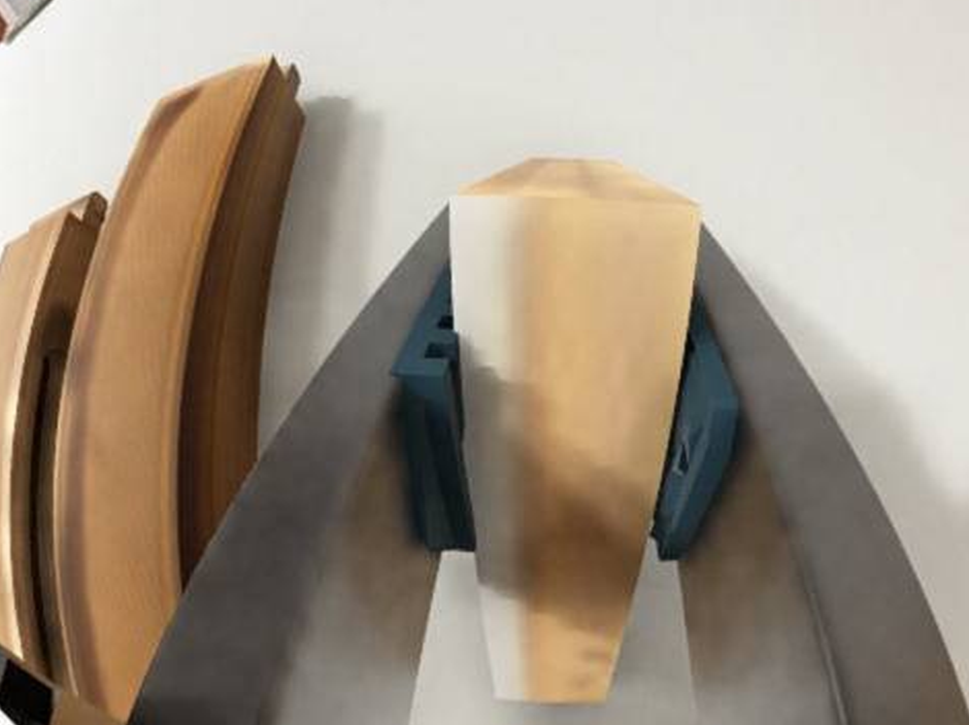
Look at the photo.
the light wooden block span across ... 18 millimeters
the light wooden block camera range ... 36 millimeters
